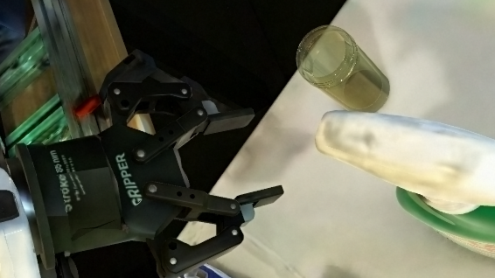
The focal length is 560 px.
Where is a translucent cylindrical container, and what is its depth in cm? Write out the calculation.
Location: (345, 80)
Edge pixels: (322, 92), (363, 51)
Size in the image = √((363 − 322)² + (92 − 51)²) = 58 px
Real size ≈ 4.3 cm
Depth = focal length × real size ÷ size in the image = 560 × 4.3 ÷ 58 = 41.5 cm
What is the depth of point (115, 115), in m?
0.39
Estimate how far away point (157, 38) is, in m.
1.17
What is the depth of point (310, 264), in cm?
51.1
